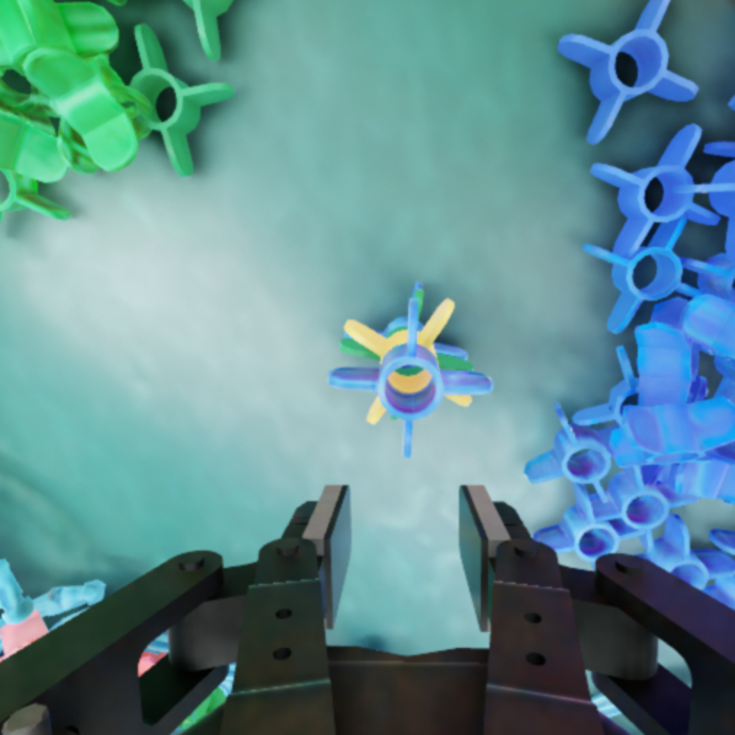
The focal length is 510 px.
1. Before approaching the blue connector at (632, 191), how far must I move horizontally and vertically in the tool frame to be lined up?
right by 3.6 inches, up by 4.2 inches
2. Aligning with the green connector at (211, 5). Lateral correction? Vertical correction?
left by 3.0 inches, up by 6.9 inches
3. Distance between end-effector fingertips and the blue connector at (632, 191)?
6.4 inches
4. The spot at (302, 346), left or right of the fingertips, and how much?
left by 1.9 inches
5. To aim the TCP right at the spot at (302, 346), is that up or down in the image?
up
